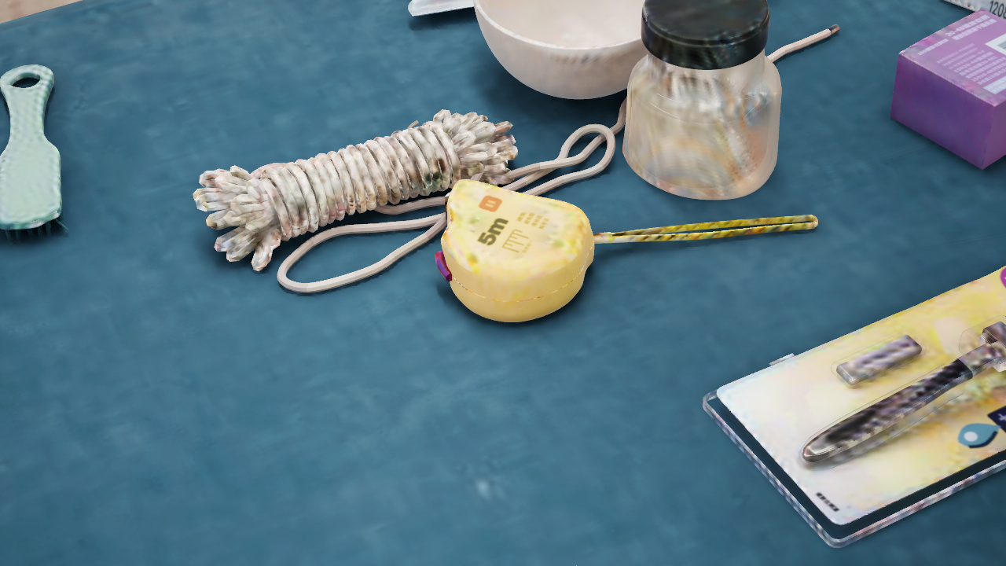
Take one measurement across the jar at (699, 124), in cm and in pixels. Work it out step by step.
Real size ≈ 8.0 cm
Edge pixels: (625, 124), (779, 124)
Apparent size = 779 − 625 = 154 px
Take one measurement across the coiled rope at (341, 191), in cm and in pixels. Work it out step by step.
Real size ≈ 17.0 cm
Edge pixels: (209, 226), (516, 147)
Apparent size = √((516 − 209)² + (226 − 147)²) = 317 px
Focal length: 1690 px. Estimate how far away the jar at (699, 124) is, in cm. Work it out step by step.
Distance from the camera = focal length × real size ÷ apparent size = 1690 × 8.0 ÷ 154 = 87.8 cm
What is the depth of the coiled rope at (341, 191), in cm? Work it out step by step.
Distance from the camera = focal length × real size ÷ apparent size = 1690 × 17.0 ÷ 317 = 90.6 cm
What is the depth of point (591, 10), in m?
1.004
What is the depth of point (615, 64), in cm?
91.5
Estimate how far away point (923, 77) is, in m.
0.911
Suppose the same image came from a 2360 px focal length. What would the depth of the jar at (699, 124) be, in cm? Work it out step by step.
Distance from the camera = focal length × real size ÷ apparent size = 2360 × 8.0 ÷ 154 = 122.6 cm
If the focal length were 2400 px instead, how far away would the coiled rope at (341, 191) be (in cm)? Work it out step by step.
Distance from the camera = focal length × real size ÷ apparent size = 2400 × 17.0 ÷ 317 = 128.7 cm
